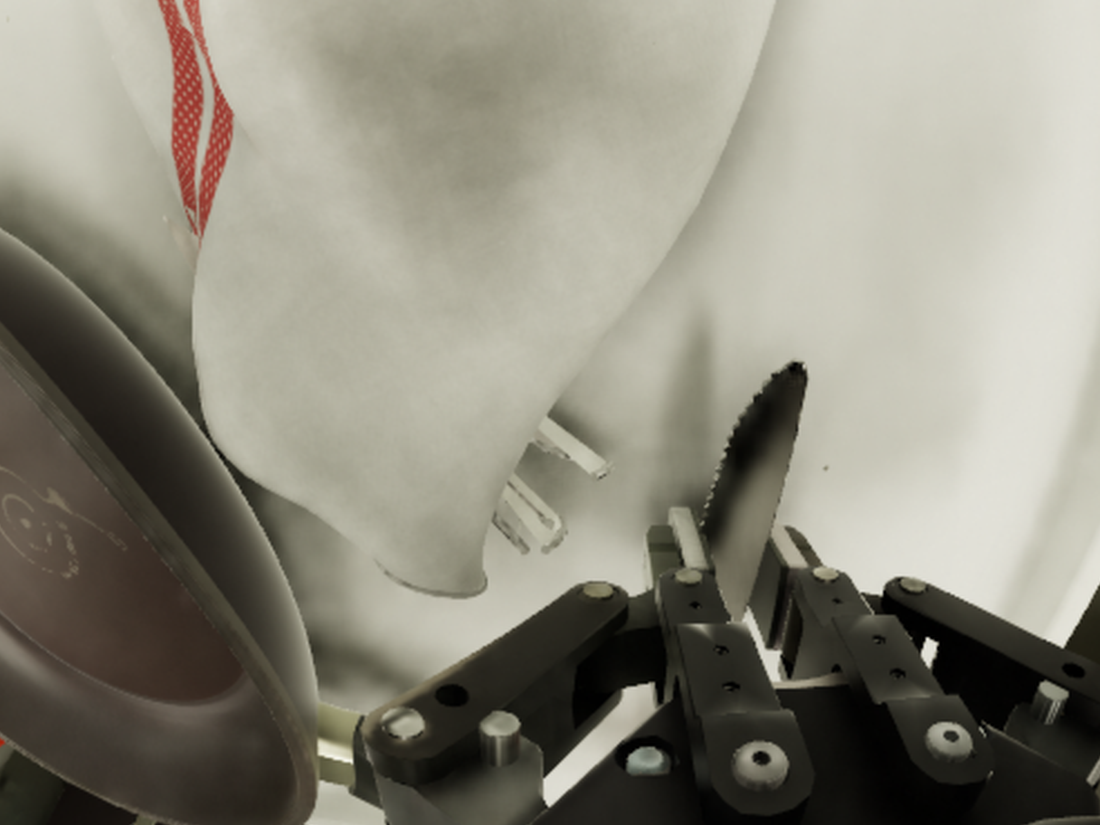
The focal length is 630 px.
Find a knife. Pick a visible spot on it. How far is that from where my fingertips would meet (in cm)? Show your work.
Where the fingertips would meet: at (715, 542), depth: about 16.6 cm
Knife: at (736, 506), depth: about 13.7 cm
Ahead = object depth - fingertip depth = 13.7 - 16.6 = -2.9 cm
Right of the fingertips: about -0.2 cm
Down from the fingertips: about -1.3 cm
Distance = sqrt(ahead^2 + right^2 + down^2) = sqrt((-2.9)^2 + (-0.2)^2 + (-1.3)^2) = 3.2 cm
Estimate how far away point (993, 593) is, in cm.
18.0
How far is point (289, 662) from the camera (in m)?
0.15
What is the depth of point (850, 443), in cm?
15.4
